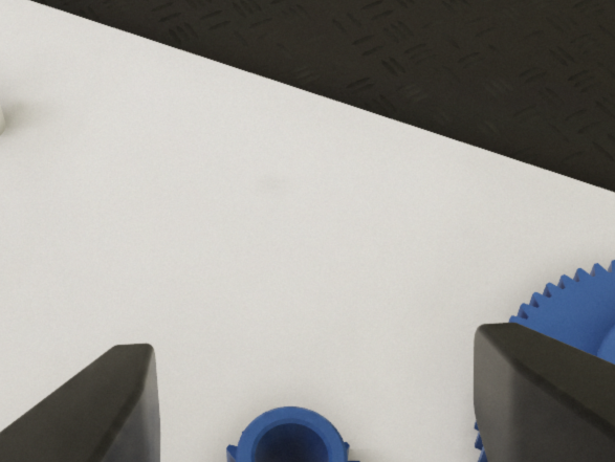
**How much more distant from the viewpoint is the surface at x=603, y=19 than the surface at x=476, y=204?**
Just about 1.7 inches.

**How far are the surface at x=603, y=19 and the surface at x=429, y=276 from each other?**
The distance is about 3.6 inches.

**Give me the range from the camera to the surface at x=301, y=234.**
About 7.8 inches.

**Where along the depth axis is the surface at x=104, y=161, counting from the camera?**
I'd estimate 8.1 inches.

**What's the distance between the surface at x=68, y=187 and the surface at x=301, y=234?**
Best guess: 1.8 inches.

